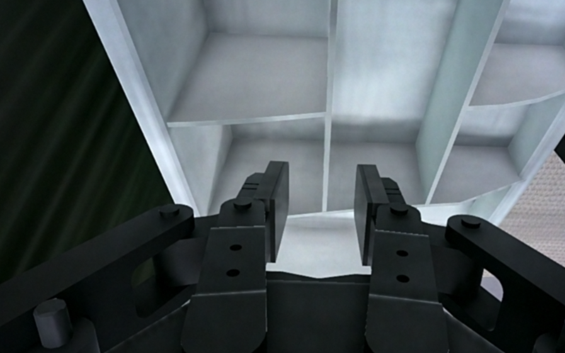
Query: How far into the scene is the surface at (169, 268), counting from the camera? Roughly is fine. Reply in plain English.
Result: The surface at (169, 268) appears at a camera distance of 4 inches.
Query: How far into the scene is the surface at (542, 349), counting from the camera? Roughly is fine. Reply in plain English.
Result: The surface at (542, 349) appears at a camera distance of 3 inches.
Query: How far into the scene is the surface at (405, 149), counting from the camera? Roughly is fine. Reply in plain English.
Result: The surface at (405, 149) appears at a camera distance of 8 inches.
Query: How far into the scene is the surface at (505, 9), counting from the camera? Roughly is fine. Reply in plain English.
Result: The surface at (505, 9) appears at a camera distance of 4 inches.
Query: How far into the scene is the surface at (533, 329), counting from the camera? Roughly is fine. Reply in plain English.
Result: The surface at (533, 329) appears at a camera distance of 3 inches.
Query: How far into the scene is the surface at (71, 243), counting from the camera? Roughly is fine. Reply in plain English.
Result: The surface at (71, 243) appears at a camera distance of 23 inches.
